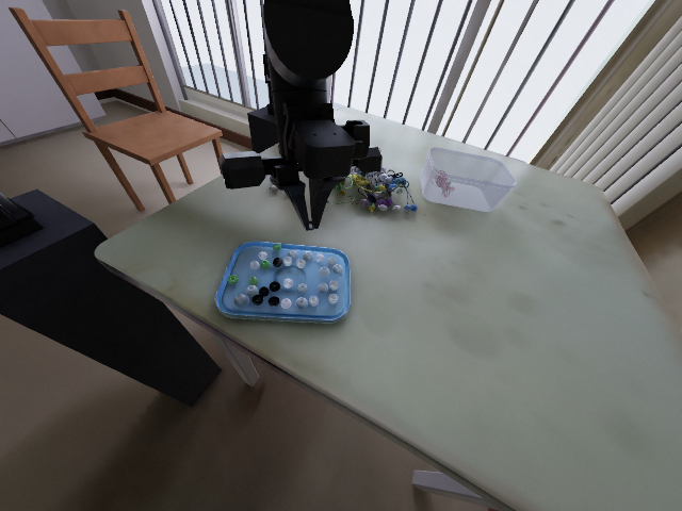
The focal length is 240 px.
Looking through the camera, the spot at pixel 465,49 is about 118 centimeters away.
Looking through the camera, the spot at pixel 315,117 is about 24 centimeters away.
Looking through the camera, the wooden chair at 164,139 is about 113 centimeters away.
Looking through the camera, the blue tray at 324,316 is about 29 centimeters away.
